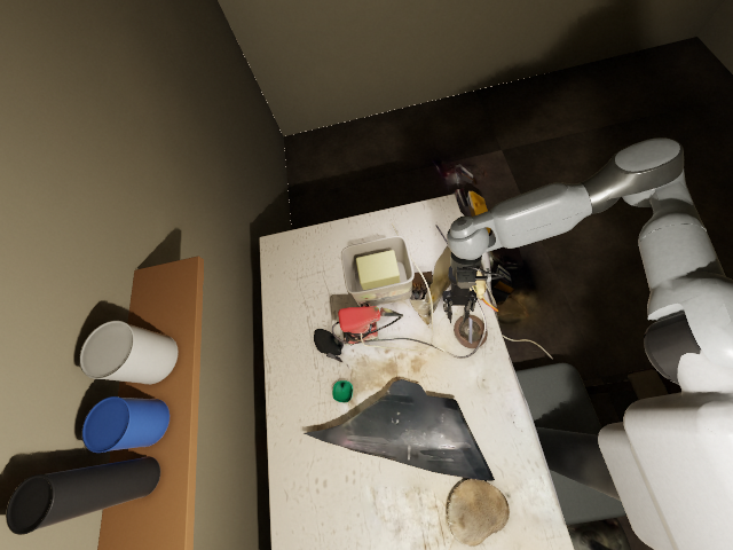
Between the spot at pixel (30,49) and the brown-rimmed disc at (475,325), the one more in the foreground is the spot at pixel (30,49).
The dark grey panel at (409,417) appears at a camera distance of 0.879 metres.
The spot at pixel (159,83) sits 1.030 metres from the camera.
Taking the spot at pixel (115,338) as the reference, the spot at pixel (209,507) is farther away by 0.274 metres.
